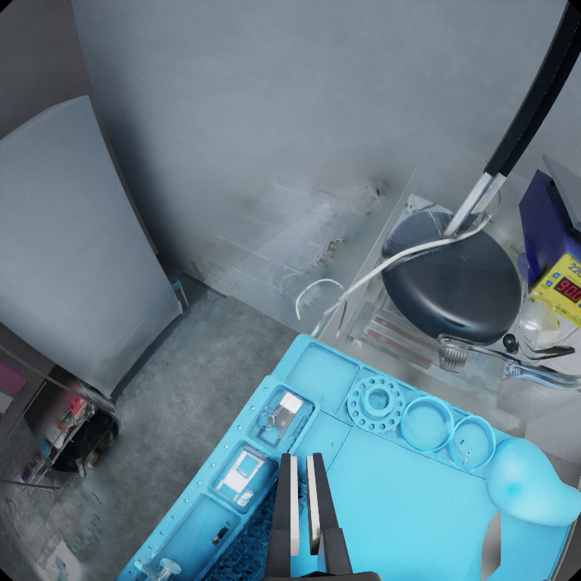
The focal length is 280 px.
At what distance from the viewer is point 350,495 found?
5.22 inches

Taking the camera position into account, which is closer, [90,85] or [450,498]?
[450,498]

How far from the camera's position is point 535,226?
0.238 metres

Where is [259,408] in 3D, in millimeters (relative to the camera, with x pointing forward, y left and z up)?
(161, 20, -73)

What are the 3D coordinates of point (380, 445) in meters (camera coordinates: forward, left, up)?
(0.151, -0.057, -0.099)

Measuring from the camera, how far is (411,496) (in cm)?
12.8

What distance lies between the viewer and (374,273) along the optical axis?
0.218 metres

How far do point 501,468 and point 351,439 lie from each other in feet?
0.367

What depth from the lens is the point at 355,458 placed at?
0.483 feet

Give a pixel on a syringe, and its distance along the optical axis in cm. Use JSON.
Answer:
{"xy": [166, 573], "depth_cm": 9.1}

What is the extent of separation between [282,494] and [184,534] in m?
0.094

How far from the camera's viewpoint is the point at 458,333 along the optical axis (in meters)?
0.181

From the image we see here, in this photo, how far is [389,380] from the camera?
0.173 m

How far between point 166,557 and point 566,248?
1.281 feet

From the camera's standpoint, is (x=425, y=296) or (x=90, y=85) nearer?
(x=425, y=296)

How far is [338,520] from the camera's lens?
0.123m

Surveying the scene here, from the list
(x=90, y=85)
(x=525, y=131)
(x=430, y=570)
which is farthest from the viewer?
(x=90, y=85)

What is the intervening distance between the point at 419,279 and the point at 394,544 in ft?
0.626
